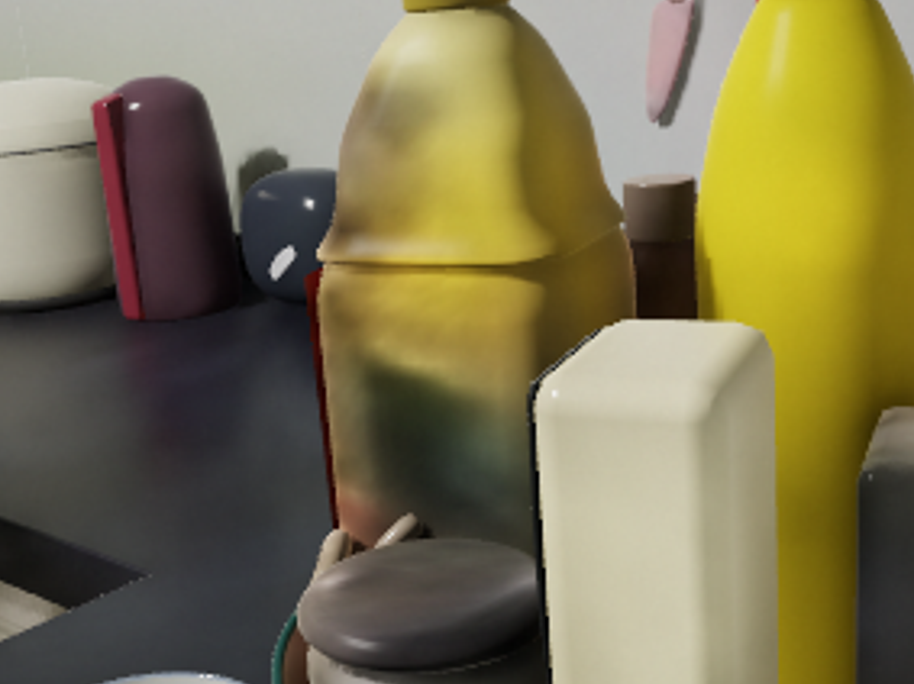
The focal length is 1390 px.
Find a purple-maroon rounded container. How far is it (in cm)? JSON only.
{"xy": [156, 127], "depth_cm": 131.6}
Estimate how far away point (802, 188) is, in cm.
42.6
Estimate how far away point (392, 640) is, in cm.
38.9
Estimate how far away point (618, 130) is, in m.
1.156
